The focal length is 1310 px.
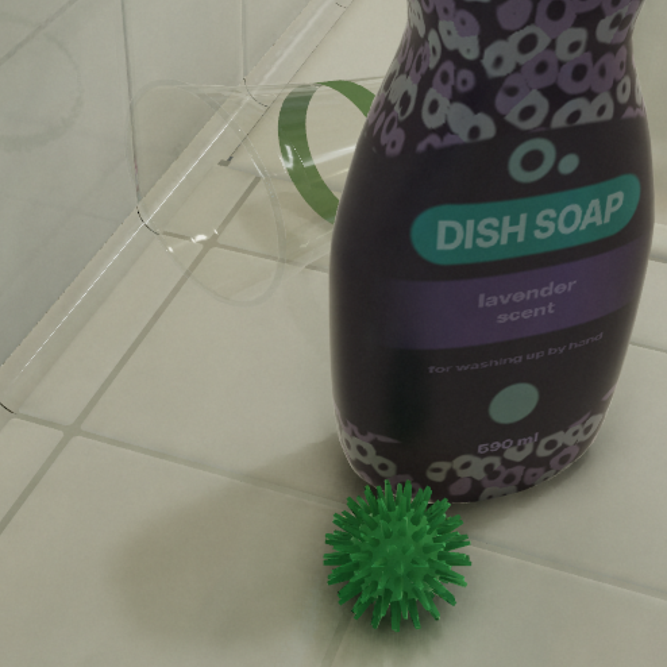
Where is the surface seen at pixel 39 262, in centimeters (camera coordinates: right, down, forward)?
(-10.2, -2.5, 45.4)

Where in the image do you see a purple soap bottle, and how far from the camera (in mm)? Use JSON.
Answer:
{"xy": [543, 243], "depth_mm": 356}

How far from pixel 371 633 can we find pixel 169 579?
6.3 cm

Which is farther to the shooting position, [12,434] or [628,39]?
[12,434]

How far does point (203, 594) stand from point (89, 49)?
0.628 feet

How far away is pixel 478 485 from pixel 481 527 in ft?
0.04

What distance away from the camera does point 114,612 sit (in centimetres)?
38.3

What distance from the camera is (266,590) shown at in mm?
390

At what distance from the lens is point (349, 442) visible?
407 mm

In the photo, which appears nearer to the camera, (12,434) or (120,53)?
(12,434)

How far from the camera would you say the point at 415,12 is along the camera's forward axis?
1.065ft

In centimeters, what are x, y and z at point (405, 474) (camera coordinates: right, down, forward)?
(2.2, 4.3, 40.5)

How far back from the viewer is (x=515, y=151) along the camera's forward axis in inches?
13.11

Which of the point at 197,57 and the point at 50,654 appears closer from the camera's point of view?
the point at 50,654

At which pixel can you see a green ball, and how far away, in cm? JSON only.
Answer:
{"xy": [384, 547], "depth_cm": 36.4}

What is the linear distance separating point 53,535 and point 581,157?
19.6 centimetres

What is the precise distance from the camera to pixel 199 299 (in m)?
0.49

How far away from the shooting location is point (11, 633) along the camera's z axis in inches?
14.81

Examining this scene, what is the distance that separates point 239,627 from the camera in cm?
38.0
